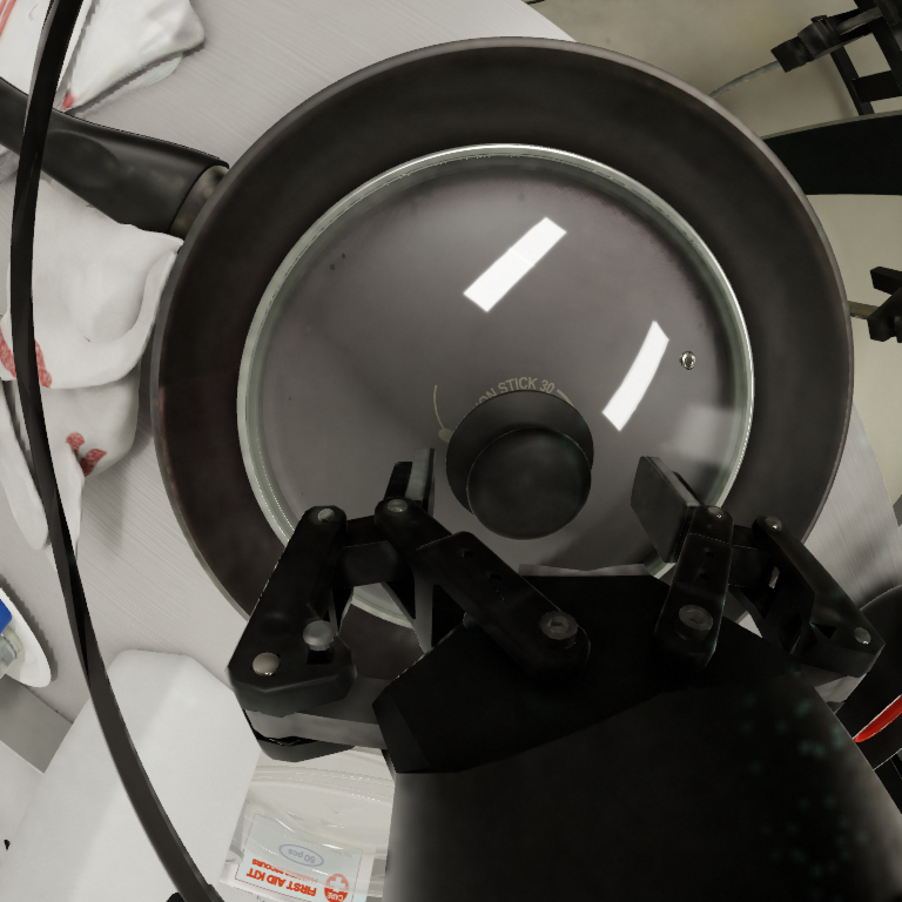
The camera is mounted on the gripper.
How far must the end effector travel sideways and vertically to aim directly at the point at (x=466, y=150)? You'd go 25 mm to the left and 117 mm up.
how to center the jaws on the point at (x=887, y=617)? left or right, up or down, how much 337 mm to the right and 155 mm down to line up with the point at (x=887, y=617).
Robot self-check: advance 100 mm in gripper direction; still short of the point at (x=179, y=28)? No
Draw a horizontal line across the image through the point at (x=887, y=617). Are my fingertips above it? Yes.
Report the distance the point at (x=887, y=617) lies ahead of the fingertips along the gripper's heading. Something like 19 mm.
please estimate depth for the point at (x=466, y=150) 149 mm or so.
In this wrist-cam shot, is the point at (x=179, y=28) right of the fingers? No
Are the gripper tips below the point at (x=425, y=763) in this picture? No.
